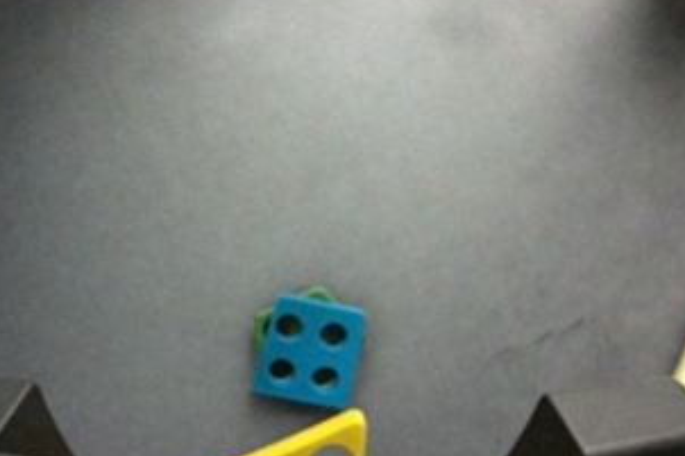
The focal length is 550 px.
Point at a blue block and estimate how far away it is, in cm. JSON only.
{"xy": [305, 389], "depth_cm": 22.4}
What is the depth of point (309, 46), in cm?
24.7
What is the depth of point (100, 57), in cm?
25.1
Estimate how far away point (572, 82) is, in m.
0.241
